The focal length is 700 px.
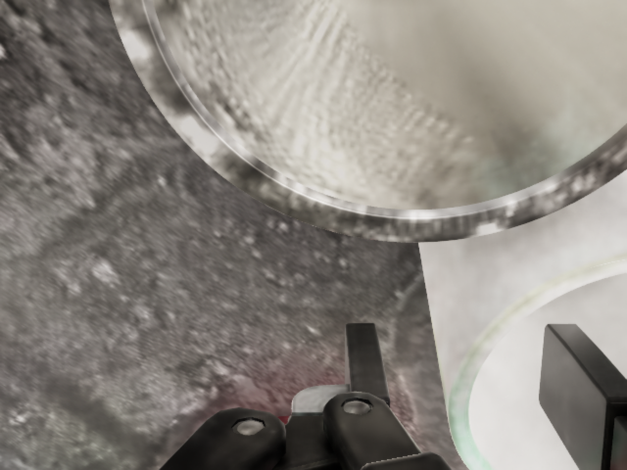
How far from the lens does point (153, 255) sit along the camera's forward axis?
24.3cm

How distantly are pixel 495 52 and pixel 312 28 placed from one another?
0.132 feet

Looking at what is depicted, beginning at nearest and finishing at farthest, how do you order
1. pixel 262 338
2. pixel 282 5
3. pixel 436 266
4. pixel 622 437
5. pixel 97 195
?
pixel 622 437 < pixel 282 5 < pixel 436 266 < pixel 97 195 < pixel 262 338

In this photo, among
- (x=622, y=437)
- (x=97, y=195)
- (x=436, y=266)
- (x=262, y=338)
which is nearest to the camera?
(x=622, y=437)

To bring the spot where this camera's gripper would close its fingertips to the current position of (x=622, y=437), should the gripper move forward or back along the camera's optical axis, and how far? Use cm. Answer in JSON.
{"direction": "back", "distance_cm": 4.3}

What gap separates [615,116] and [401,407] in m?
0.176

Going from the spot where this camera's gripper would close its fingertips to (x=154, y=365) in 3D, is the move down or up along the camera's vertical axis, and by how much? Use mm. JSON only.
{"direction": "down", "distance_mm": 21}

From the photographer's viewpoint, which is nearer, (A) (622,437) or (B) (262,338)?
(A) (622,437)

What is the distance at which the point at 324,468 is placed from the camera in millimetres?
116

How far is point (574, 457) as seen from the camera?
14.5 centimetres

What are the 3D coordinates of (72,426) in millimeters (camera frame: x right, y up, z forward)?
(-100, -79, 288)

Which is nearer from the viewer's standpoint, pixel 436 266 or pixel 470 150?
pixel 470 150

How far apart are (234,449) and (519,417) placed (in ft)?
0.365

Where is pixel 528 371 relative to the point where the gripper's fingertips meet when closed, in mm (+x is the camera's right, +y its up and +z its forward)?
(31, -12, 44)

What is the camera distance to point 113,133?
22.0cm

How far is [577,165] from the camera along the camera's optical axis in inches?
5.21

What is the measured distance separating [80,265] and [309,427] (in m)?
0.148

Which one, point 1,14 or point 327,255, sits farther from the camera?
point 327,255

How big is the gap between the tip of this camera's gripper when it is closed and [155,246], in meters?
0.118

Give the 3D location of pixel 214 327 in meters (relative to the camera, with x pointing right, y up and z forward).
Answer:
(-0.037, -0.034, 0.259)

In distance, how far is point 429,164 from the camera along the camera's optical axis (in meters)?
0.144

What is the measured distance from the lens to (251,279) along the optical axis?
248 millimetres

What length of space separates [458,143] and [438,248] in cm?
4.9

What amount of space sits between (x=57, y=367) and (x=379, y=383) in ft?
0.583

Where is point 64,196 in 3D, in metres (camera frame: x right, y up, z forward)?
(-0.083, 0.013, 0.231)

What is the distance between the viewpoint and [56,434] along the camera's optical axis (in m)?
0.290

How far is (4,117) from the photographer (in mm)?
217
